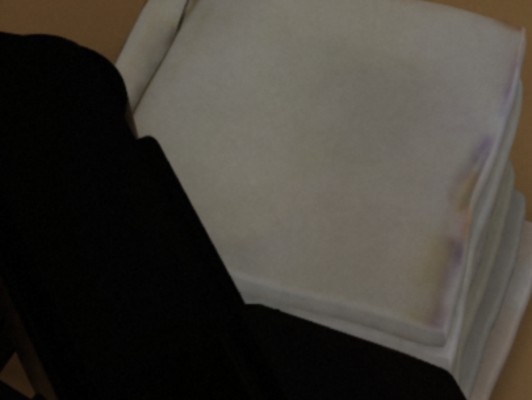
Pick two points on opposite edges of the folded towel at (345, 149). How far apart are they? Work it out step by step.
Actual size ≈ 14.5 cm
Endpoints: (142, 92), (484, 188)
Size in pixels = √((484 − 142)² + (188 − 92)²) = 355 px
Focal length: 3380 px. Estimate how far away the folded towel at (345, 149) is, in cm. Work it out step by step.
Distance = focal length × actual size ÷ size in pixels = 3380 × 14.5 ÷ 355 = 138.1 cm
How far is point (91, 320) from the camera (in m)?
0.903
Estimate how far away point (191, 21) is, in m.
1.378
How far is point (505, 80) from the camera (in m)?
1.352
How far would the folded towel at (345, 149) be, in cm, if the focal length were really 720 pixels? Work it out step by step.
Distance = focal length × actual size ÷ size in pixels = 720 × 14.5 ÷ 355 = 29.4 cm
